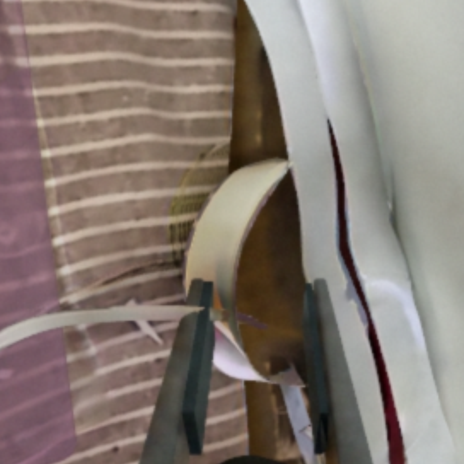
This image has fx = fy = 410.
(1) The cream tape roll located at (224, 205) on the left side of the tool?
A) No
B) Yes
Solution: B) Yes
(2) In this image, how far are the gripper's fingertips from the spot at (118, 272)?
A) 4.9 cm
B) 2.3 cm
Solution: A) 4.9 cm
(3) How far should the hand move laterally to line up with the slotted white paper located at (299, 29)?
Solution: Right 1.4 cm.
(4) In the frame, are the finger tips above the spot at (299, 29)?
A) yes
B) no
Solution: B) no
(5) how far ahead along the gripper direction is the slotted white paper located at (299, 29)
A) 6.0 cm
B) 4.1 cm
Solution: A) 6.0 cm
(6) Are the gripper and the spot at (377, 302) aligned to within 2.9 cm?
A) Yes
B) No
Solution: B) No
